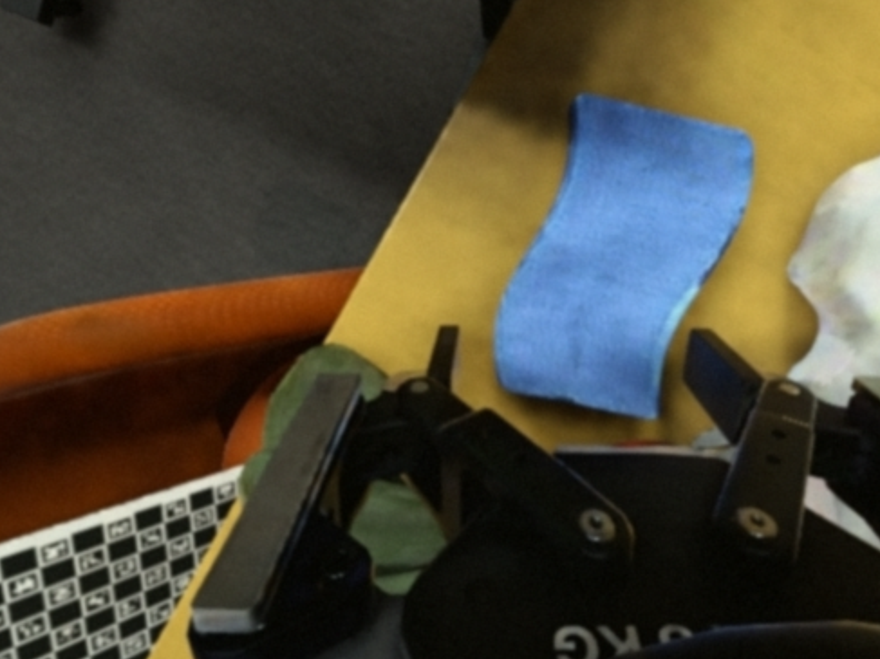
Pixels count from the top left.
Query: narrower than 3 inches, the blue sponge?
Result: yes
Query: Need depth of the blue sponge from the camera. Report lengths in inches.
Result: The blue sponge lies at roughly 6 inches from the camera.
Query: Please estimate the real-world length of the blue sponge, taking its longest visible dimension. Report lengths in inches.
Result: Measured end to end, the blue sponge is approximately 4 inches.
